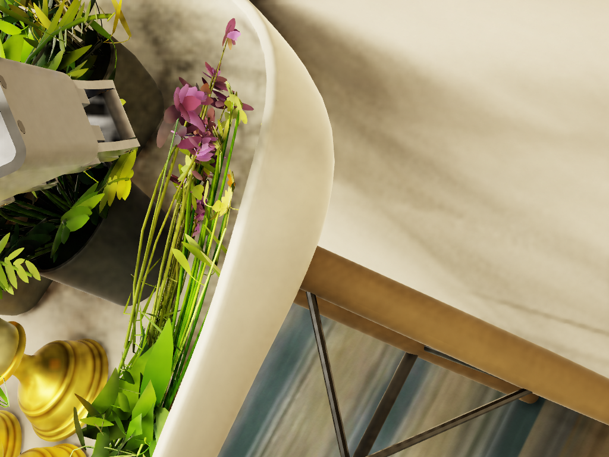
What's the distance to point (340, 279) from the camera position? Roughly is fine. -> 84 centimetres.
So which is further, point (468, 271) or point (296, 388)? -> Point (296, 388).
Looking at this photo, what's the depth of point (338, 53)? Roughly is fine. -> 84 centimetres.
Distance of point (216, 80) from the lens? Roughly is fine. -> 81 centimetres.
distance from camera to point (414, 450)? Roughly is fine. -> 164 centimetres.
what is distance of point (212, 429) to the camera
Roughly is fine. -> 69 centimetres.
